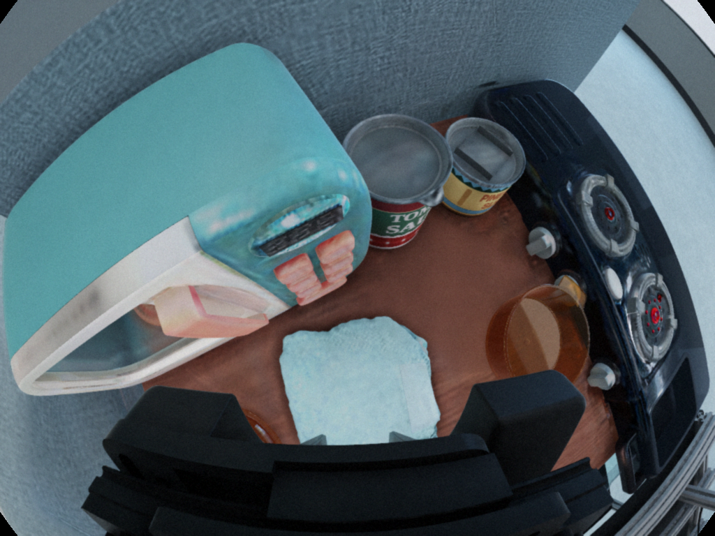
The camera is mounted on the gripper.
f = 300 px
Q: Range to the dark blue toy stove @ (552, 192) in cm? Leave out the unit.
A: 21.3
Q: Work out whether the teal toy microwave @ (212, 225) or the stove knob @ (601, 376) is the more distant one.
A: stove knob
Q: If I drew a straight line from the dark blue toy stove @ (552, 192) to the stove knob @ (601, 376), how long would it be in cm? Leave out the unit.
A: 17.2
Q: How far into the scene is the orange pot @ (544, 338), counting from the camera in cm? Leave out the unit.
A: 22.3
Q: I want to know how far pixel (584, 166) is from the camera. (in cm) Leave out the unit.
A: 22.3
Q: Pixel (445, 254) — depth in cm? Leave out the unit.
A: 24.1
Q: How far is pixel (226, 305) from me, looking through this camera in cm? Leave out the unit.
A: 14.9
Q: Could you figure out which of pixel (422, 317) and pixel (365, 16) is farther away?
A: pixel (422, 317)
